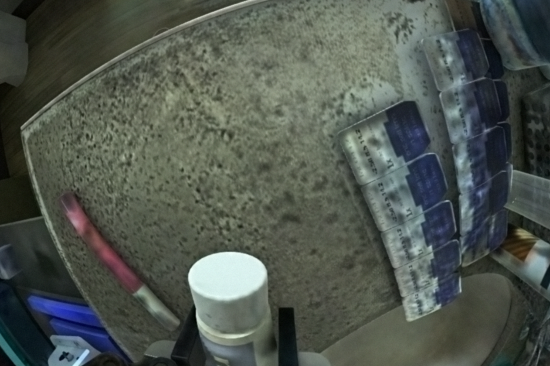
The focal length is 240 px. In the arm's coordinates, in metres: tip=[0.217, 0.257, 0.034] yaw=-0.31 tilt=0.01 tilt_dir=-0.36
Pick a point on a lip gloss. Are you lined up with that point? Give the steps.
Lip gloss: at (141, 294)
Going straight down, the gripper lands at: (250, 278)
Offset right in the image ~ -0.075 m
Offset up in the image ~ -0.017 m
Image right, in the arm's axes = (cos(yaw), sin(yaw)) = (cos(-0.31), sin(-0.31)) = (0.952, -0.305)
Image up, in the arm's axes = (-sin(yaw), cos(yaw)) = (0.305, 0.952)
Move = offset right * image right + offset up * image up = -0.075 * (0.952, -0.305) + (-0.017) * (0.305, 0.952) = (-0.077, 0.007) m
Target = tip + move = (0.217, 0.257) + (-0.077, 0.007) = (0.140, 0.264) m
Length of the move = sqrt((-0.077)**2 + 0.007**2) = 0.077 m
Lined up (within 0.02 m)? 0.077 >= 0.02, so no
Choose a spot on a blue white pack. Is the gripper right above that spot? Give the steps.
Blue white pack: at (380, 146)
Going straight down, the gripper lands at: (250, 278)
Offset right in the image ~ 0.066 m
Offset up in the image ~ 0.081 m
Image right, in the arm's axes = (cos(yaw), sin(yaw)) = (cos(-0.31), sin(-0.31)) = (0.952, -0.305)
Image up, in the arm's axes = (-sin(yaw), cos(yaw)) = (0.305, 0.952)
Move = offset right * image right + offset up * image up = 0.066 * (0.952, -0.305) + 0.081 * (0.305, 0.952) = (0.088, 0.057) m
Target = tip + move = (0.217, 0.257) + (0.088, 0.057) = (0.305, 0.314) m
Length of the move = sqrt(0.088**2 + 0.057**2) = 0.105 m
Lined up (within 0.02 m)? 0.105 >= 0.02, so no
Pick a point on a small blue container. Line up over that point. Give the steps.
Small blue container: at (520, 47)
Going straight down, the gripper lands at: (250, 278)
Offset right in the image ~ 0.174 m
Offset up in the image ~ 0.150 m
Image right, in the arm's axes = (cos(yaw), sin(yaw)) = (cos(-0.31), sin(-0.31)) = (0.952, -0.305)
Image up, in the arm's axes = (-sin(yaw), cos(yaw)) = (0.305, 0.952)
Move = offset right * image right + offset up * image up = 0.174 * (0.952, -0.305) + 0.150 * (0.305, 0.952) = (0.211, 0.090) m
Target = tip + move = (0.217, 0.257) + (0.211, 0.090) = (0.428, 0.347) m
Length of the move = sqrt(0.211**2 + 0.090**2) = 0.229 m
Lined up before moving (within 0.02 m)? 0.229 >= 0.02, so no
